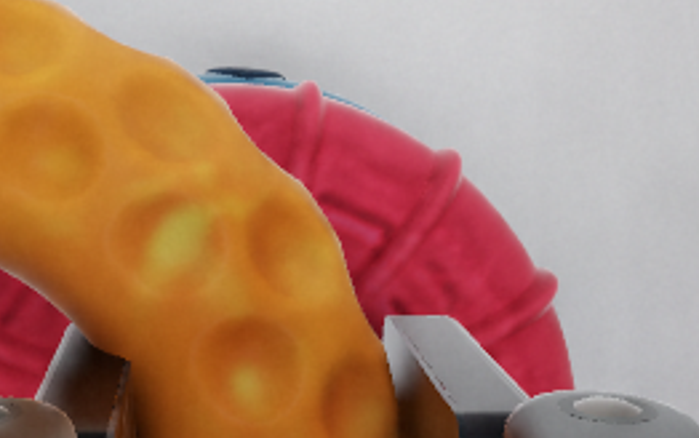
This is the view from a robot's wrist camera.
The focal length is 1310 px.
The orange ring at <228, 313> appears at a camera distance of 10.1 centimeters.
In terms of distance to the camera, between the point at <38, 172> and the point at <460, 196> the larger belongs to the point at <460, 196>.
The distance from the camera to the point at <97, 9> is 21.1 centimeters.
